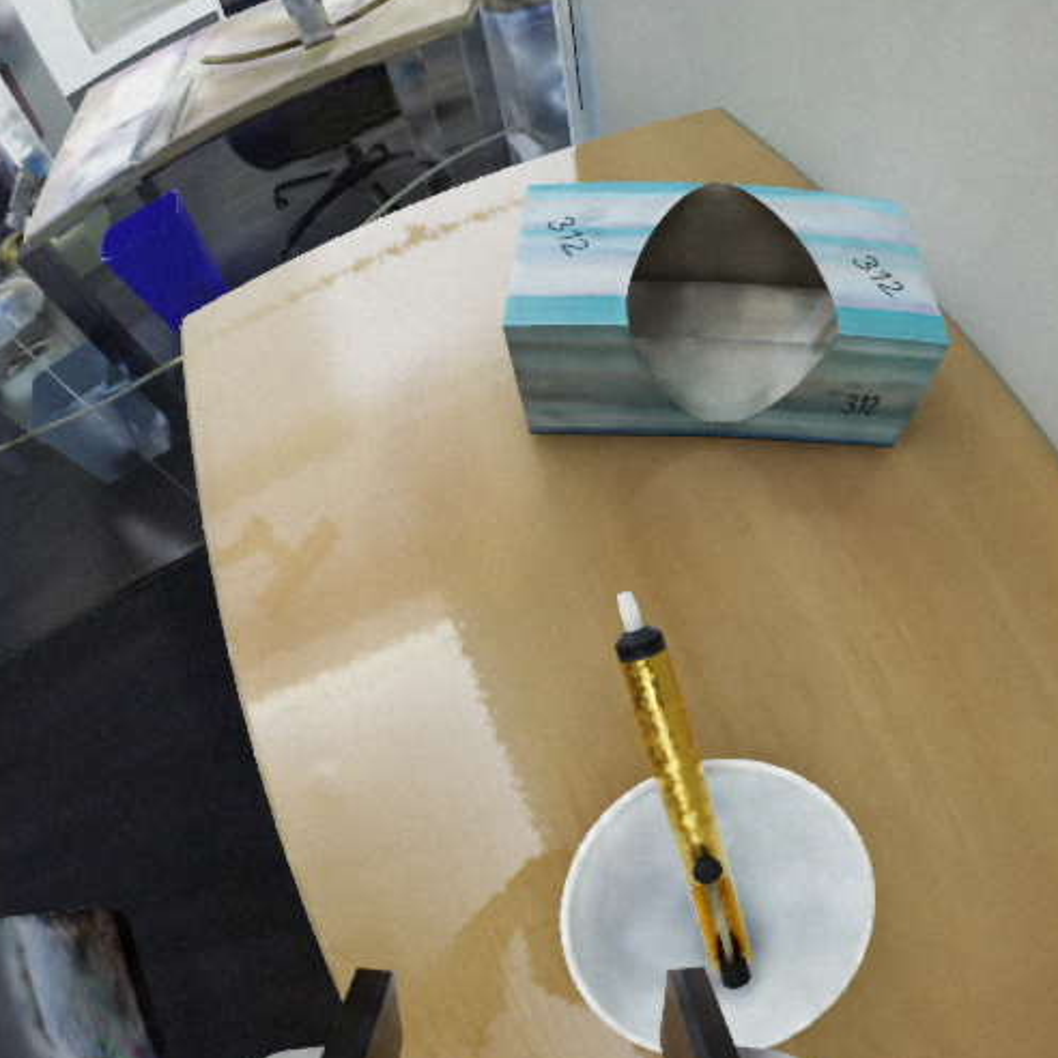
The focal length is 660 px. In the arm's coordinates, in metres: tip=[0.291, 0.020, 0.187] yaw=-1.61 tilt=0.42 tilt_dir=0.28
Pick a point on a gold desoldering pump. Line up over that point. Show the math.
Gold desoldering pump: at (674, 785)
Going straight down, the gripper lands at: (577, 908)
Gap right in the image ≈ 0.038 m
Gap up in the image ≈ 0.050 m
Image right, in the arm's axes = (cos(yaw), sin(yaw)) = (cos(-1.61), sin(-1.61)) = (-0.039, -0.999)
Image up, in the arm's axes = (-sin(yaw), cos(yaw)) = (0.999, -0.039)
Move = gap right × image right + gap up × image up = 0.038 × (-0.039, -0.999) + 0.050 × (0.999, -0.039) = (0.048, -0.040) m
Target = tip + move = (0.291, 0.020) + (0.048, -0.040) = (0.339, -0.020) m
Distance to move = √(0.048² + (-0.040)²) = 0.062 m
Lined up to begin with (within 0.02 m)? 0.062 ≥ 0.02, so no
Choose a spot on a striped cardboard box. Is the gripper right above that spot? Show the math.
Striped cardboard box: at (848, 259)
Going straight down, the gripper lands at: (577, 908)
Gap right in the image ≈ 0.157 m
Gap up in the image ≈ 0.297 m
Image right, in the arm's axes = (cos(yaw), sin(yaw)) = (cos(-1.61), sin(-1.61)) = (-0.039, -0.999)
Image up, in the arm's axes = (-sin(yaw), cos(yaw)) = (0.999, -0.039)
Move = gap right × image right + gap up × image up = 0.157 × (-0.039, -0.999) + 0.297 × (0.999, -0.039) = (0.291, -0.168) m
Target = tip + move = (0.291, 0.020) + (0.291, -0.168) = (0.582, -0.148) m
Distance to move = √(0.291² + (-0.168)²) = 0.336 m
Lined up (within 0.02 m)? 0.336 ≥ 0.02, so no
